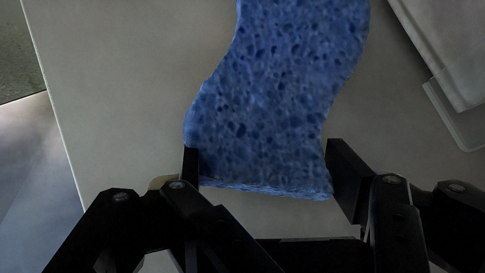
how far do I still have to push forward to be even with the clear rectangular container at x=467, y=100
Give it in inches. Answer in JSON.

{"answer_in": 1.4}

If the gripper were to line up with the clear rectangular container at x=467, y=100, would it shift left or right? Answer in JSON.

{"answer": "right"}

